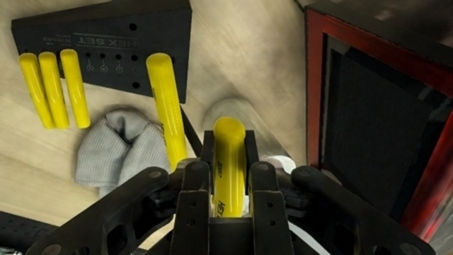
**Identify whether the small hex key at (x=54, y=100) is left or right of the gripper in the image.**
left

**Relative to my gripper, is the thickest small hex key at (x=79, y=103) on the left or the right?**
left

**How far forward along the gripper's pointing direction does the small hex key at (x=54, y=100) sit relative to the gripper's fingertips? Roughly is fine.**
8 cm

